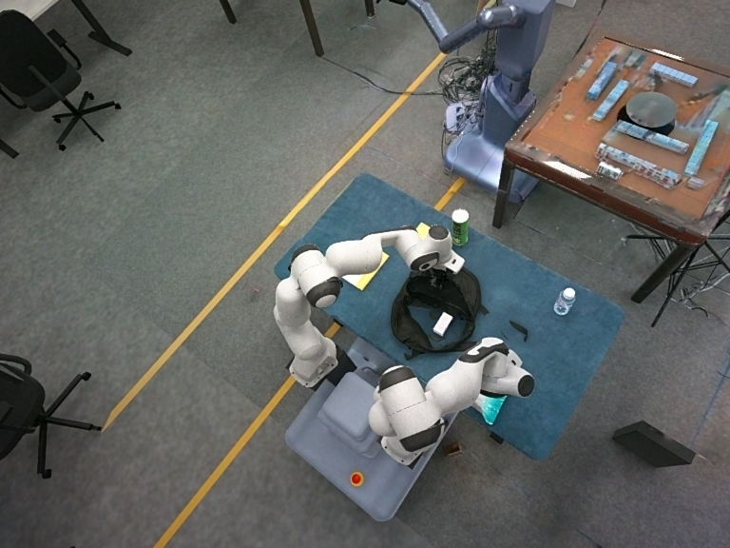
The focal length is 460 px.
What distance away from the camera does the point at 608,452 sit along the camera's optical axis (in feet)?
7.62

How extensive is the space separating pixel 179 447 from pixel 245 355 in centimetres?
64.5

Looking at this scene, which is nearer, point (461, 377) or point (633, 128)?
point (461, 377)

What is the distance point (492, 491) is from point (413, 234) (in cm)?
152.3

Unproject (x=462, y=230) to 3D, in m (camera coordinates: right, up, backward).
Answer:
(0.424, 0.188, -1.985)

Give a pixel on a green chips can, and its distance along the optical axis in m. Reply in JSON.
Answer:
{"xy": [460, 217], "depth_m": 1.935}

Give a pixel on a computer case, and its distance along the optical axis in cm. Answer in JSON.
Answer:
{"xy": [646, 437], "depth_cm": 201.4}

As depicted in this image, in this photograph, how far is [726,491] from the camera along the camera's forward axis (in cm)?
217.3

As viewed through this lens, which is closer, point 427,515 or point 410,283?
point 410,283

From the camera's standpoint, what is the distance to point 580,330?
1.85 metres

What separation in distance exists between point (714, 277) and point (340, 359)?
2211mm

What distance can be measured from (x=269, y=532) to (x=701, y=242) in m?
2.52

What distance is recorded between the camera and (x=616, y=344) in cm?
253.7

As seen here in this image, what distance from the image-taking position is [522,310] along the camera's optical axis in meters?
1.92

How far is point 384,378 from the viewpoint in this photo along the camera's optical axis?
1.18 metres

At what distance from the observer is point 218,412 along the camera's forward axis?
2749mm

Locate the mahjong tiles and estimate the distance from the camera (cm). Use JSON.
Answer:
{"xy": [666, 175], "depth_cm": 203.9}

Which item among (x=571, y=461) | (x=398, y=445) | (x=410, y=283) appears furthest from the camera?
(x=571, y=461)

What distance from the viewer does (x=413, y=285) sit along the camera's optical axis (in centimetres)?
193.3

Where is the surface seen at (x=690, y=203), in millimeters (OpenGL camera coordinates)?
(1431, 311, -2005)

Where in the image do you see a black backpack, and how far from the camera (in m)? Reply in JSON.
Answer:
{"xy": [470, 298], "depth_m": 1.951}
